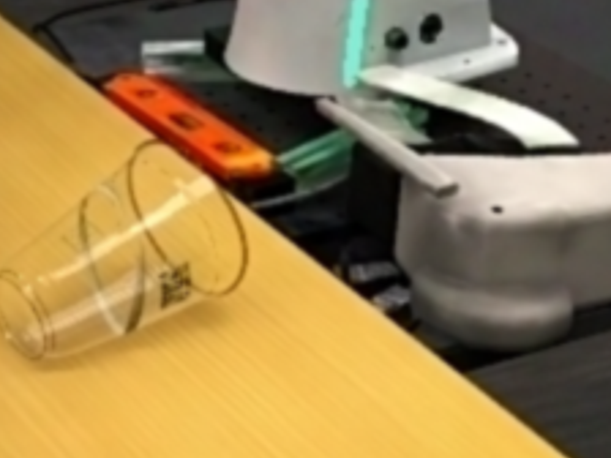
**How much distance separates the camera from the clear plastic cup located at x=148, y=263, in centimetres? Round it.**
100

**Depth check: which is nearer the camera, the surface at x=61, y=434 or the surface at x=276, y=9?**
surface at x=61, y=434

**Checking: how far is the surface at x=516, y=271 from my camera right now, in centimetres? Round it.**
129

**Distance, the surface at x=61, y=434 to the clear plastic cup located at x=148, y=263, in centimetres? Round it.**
10

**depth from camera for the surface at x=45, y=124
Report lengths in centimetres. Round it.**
126

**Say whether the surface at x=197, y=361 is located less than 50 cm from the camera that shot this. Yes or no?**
no

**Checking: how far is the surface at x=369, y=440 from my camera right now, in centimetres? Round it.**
96

